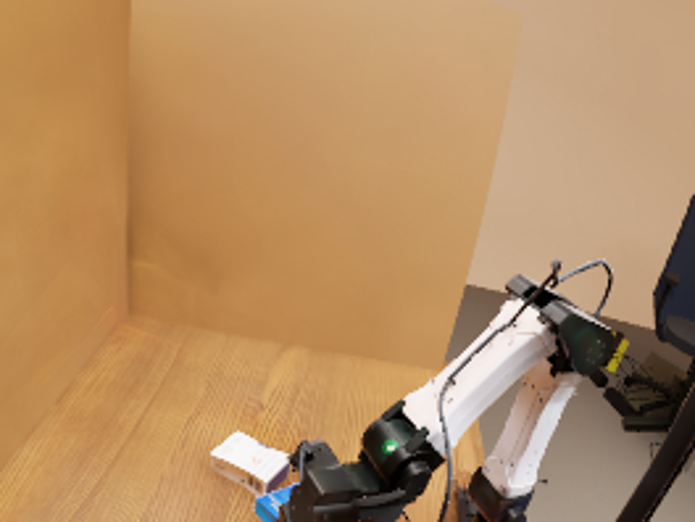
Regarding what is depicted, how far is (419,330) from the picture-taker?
1.348 metres

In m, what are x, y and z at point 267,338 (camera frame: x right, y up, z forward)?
(-0.179, -0.173, 1.364)

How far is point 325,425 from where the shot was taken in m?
1.113

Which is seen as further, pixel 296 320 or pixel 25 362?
pixel 296 320

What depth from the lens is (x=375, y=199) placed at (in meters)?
1.245

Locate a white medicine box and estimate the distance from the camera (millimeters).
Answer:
(243, 465), 908 millimeters

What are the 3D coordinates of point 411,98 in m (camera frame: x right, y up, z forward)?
(0.130, 0.312, 1.171)

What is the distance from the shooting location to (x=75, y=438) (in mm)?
936

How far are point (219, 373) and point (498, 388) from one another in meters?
0.707

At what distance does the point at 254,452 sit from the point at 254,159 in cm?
57.9

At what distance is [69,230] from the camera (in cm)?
100.2

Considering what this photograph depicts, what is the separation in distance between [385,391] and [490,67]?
0.682 m

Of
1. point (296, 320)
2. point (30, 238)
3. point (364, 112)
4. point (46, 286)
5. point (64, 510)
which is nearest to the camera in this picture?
point (64, 510)

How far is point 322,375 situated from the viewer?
1.273m

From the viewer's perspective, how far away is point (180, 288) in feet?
4.342

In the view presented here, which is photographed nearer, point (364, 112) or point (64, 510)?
point (64, 510)

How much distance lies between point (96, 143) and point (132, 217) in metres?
0.242

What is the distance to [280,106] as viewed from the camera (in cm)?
118.0
